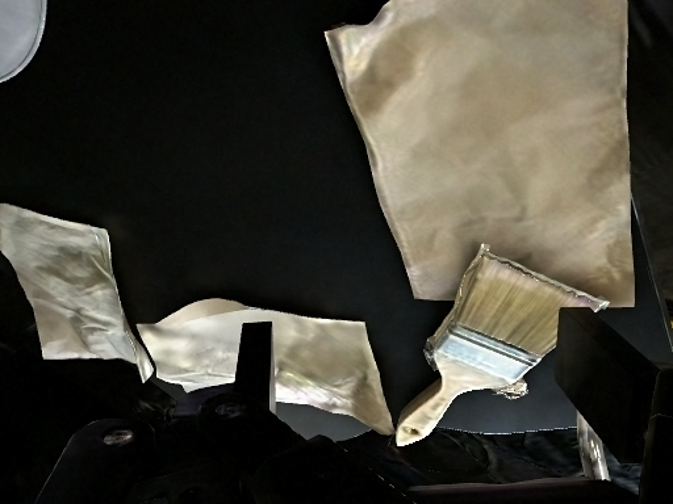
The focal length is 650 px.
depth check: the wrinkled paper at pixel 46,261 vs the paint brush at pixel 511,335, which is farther The wrinkled paper
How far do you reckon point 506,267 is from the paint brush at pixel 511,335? 46 mm
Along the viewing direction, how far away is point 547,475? 1856 mm
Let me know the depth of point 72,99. 333 mm
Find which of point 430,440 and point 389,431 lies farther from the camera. Point 430,440
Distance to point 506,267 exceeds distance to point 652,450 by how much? 203 mm
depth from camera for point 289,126 299 mm
